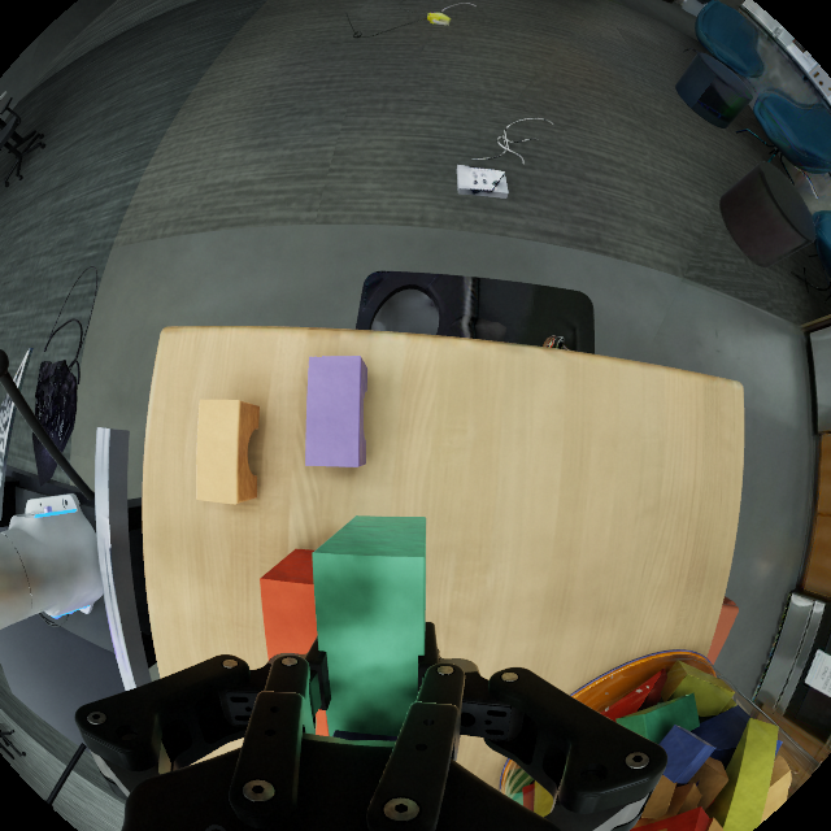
- How much does the wrist need to advance for the fingertips to be even with the small wooden arch block located at (227,482)? Tell me briefly.
- Roughly 9.6 cm.
- fingers -> the purple small arch block located at (335,436): lateral, vertical, depth? Tell me briefly.
- You'd move 3.8 cm left, 9.1 cm up and 9.6 cm forward.
- by how far is the small wooden arch block located at (227,482) above or below the gripper axis in the wrist cam image
Tell me briefly.
- 5.8 cm up in the wrist view.
- distance left right from fingers to the small wooden arch block located at (227,482)? Tell me briefly.
- 11.8 cm left or so.
